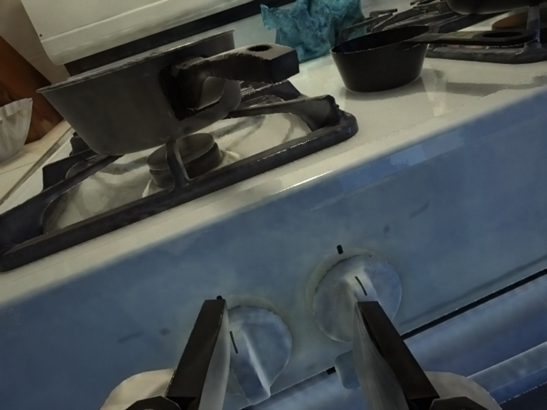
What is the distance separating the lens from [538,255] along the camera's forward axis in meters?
0.227

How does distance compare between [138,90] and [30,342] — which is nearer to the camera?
[30,342]

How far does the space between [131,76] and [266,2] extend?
539 millimetres

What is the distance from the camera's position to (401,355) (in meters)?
0.071

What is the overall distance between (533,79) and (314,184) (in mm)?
162

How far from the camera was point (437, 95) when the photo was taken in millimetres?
248

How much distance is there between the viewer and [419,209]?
19.7 cm

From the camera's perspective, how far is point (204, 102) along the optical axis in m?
0.217

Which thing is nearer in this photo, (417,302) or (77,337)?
(77,337)

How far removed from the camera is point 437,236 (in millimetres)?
205

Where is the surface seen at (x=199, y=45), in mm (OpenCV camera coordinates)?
(-50, -108, 222)

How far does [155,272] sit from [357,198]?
0.117m

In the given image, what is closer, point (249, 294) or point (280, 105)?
point (249, 294)

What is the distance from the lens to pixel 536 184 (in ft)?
0.691

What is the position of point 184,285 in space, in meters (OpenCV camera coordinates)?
(-0.048, 0.044, 0.178)

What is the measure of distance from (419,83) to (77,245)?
0.290 m

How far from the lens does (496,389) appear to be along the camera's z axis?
0.694 feet
